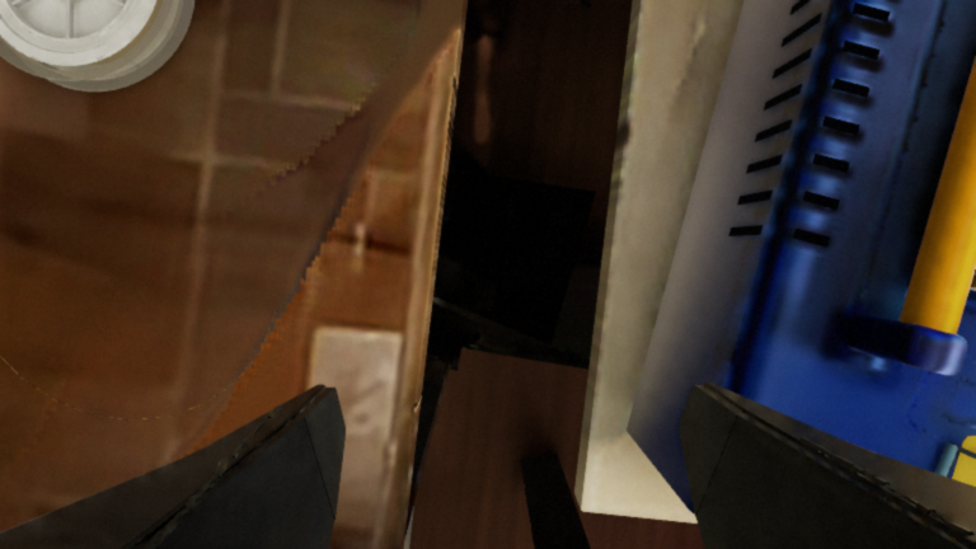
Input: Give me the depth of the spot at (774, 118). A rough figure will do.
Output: 7 in.
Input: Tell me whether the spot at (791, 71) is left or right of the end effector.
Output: Right.
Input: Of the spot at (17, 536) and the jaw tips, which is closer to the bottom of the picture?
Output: The spot at (17, 536).
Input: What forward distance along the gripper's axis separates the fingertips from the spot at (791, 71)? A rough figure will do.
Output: 4 in.
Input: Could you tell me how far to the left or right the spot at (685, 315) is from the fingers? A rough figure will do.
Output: Right 2 in.
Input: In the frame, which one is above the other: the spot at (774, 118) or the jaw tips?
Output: The spot at (774, 118).
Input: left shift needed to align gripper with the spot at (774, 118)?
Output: No.
